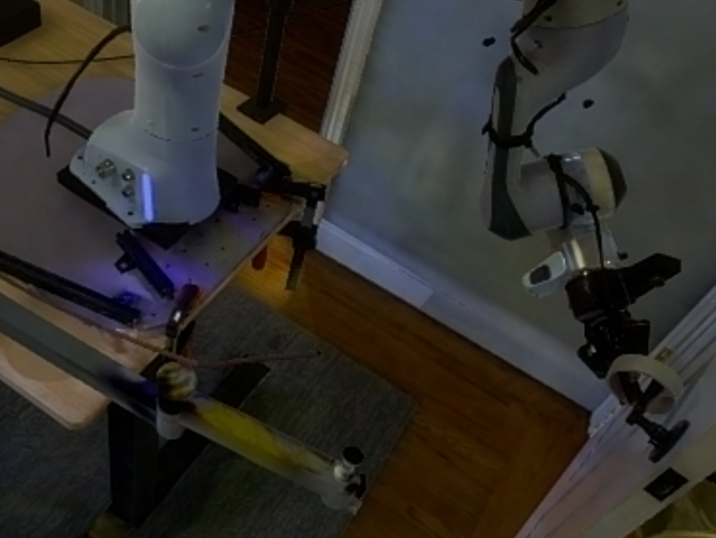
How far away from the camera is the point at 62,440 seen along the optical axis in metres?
1.644

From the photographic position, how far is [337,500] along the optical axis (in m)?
0.522

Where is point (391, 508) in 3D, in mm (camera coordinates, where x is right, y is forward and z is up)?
(75, 1755, -573)

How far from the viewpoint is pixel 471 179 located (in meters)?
1.844

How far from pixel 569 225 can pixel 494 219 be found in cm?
10.0

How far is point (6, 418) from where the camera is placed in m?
1.642

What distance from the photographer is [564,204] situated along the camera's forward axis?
0.988 meters

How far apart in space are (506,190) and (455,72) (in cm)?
79.1

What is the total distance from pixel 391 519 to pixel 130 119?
45.96 inches

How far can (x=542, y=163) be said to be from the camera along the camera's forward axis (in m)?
1.009

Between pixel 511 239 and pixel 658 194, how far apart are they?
29.90 inches

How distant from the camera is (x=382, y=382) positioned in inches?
78.04

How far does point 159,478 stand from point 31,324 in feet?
3.615

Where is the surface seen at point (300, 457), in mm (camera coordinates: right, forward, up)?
(-42, 518, -135)

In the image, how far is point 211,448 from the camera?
1.729m

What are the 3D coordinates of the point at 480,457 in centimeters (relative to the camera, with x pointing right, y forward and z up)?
(30.6, 191.1, -48.6)

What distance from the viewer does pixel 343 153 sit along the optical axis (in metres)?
1.280
